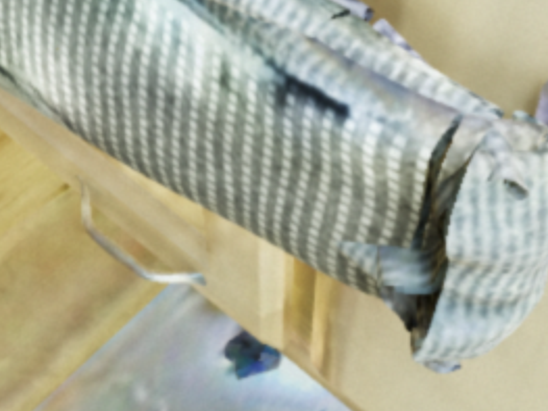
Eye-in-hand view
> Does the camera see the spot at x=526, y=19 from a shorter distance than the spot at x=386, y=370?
Yes.
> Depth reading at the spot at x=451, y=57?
About 23.6 cm.
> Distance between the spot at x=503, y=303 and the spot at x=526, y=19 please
About 7.6 cm.
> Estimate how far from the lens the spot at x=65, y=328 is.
About 177.7 cm.
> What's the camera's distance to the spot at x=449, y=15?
About 22.6 cm.
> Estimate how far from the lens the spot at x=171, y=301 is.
About 210.2 cm.
